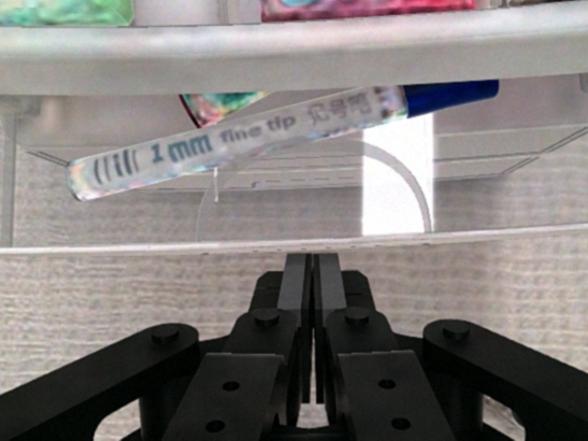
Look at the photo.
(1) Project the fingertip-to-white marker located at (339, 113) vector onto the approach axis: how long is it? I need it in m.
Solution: 0.043 metres
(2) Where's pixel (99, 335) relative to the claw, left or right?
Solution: left
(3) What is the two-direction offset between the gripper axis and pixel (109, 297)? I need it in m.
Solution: left by 0.113 metres, down by 0.070 metres
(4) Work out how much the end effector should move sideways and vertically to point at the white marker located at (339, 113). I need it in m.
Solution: right by 0.008 metres, up by 0.043 metres
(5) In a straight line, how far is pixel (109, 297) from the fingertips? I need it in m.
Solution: 0.206 metres
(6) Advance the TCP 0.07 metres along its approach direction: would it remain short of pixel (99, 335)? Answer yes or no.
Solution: yes
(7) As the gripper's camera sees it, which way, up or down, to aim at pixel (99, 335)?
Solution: down
